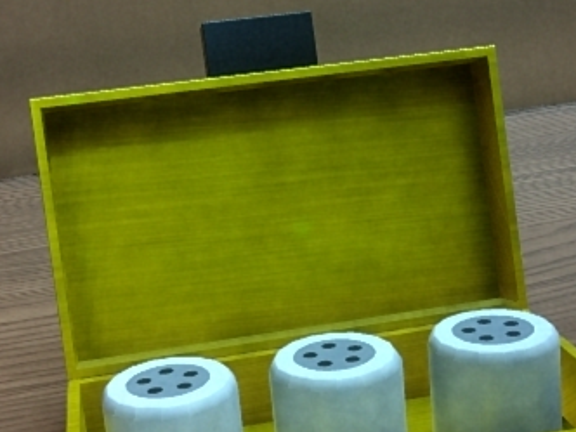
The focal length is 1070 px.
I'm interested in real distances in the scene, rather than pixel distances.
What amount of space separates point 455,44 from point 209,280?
0.44 meters

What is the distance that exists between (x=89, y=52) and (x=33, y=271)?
0.732 ft

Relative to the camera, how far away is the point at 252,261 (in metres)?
0.29

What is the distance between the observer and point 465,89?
303 millimetres

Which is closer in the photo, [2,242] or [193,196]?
[193,196]

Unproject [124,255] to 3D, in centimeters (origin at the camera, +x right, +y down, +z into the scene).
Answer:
(-4.4, 1.1, 28.8)

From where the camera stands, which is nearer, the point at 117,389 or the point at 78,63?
the point at 117,389

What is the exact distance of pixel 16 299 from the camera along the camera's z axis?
1.379 feet

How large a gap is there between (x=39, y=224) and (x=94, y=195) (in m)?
0.26

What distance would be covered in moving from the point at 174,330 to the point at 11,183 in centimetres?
37.8

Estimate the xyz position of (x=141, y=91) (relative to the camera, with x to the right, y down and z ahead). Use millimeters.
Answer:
(-38, -32, 274)

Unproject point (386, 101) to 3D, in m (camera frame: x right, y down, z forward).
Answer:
(0.027, -0.032, 0.299)

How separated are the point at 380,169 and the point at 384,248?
0.073 feet

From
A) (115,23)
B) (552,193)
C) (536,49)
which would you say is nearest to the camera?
(552,193)

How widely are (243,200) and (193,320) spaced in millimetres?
35

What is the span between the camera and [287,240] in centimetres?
29.5

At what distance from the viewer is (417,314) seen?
291 millimetres

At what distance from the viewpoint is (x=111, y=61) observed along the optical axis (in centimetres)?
64.6

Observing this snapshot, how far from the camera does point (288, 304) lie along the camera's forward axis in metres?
0.29

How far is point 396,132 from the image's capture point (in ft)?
0.98

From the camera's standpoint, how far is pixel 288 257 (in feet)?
0.97

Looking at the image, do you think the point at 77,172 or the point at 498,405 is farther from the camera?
the point at 77,172

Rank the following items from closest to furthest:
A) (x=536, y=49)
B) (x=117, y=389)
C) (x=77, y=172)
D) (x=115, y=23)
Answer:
(x=117, y=389), (x=77, y=172), (x=115, y=23), (x=536, y=49)
